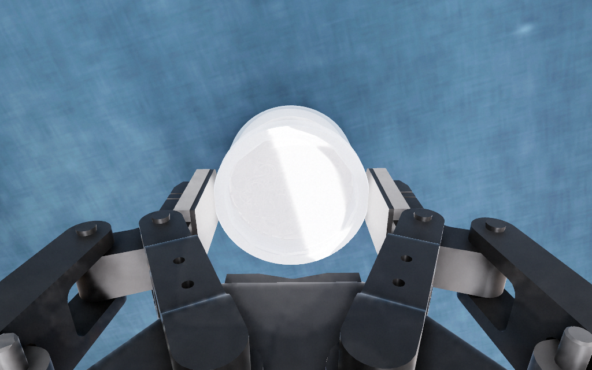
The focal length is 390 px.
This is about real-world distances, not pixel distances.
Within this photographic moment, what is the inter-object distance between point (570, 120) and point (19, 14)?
253mm

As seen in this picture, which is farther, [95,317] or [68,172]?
[68,172]

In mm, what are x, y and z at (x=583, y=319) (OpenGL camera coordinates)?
(55, -26, -75)

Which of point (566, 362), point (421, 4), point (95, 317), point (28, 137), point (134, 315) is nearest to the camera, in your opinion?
point (566, 362)

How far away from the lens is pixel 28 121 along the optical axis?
184 mm

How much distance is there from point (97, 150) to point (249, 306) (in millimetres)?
146

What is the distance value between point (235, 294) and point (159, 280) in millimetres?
16

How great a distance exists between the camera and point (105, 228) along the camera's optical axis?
107 millimetres

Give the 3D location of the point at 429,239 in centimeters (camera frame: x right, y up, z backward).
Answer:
(3.5, -1.4, -10.2)

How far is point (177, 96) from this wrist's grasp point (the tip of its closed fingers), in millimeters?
73

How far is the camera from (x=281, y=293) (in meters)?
0.084

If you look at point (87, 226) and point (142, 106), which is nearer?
point (87, 226)

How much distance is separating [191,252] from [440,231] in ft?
0.213

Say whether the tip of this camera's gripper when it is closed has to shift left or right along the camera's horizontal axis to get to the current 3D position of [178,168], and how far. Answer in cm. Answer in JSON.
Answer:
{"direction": "left", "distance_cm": 5.7}

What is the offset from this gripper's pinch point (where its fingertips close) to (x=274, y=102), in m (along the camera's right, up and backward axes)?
(-0.008, 0.042, -0.027)

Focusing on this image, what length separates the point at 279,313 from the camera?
3.09 inches

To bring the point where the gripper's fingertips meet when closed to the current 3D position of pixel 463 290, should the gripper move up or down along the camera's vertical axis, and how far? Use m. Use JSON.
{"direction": "down", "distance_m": 0.027}

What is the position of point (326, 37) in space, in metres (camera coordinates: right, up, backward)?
(0.014, 0.064, -0.172)

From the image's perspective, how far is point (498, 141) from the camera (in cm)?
19.3

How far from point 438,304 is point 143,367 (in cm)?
20.5

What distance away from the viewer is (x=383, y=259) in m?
0.085

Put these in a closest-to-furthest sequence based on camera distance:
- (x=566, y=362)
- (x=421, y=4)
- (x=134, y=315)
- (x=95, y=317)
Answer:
(x=566, y=362)
(x=95, y=317)
(x=421, y=4)
(x=134, y=315)

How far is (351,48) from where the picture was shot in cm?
17.4

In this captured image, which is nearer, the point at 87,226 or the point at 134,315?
the point at 87,226

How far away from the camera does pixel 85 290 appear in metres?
0.107

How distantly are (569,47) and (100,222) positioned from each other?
202 millimetres

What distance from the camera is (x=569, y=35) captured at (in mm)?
173
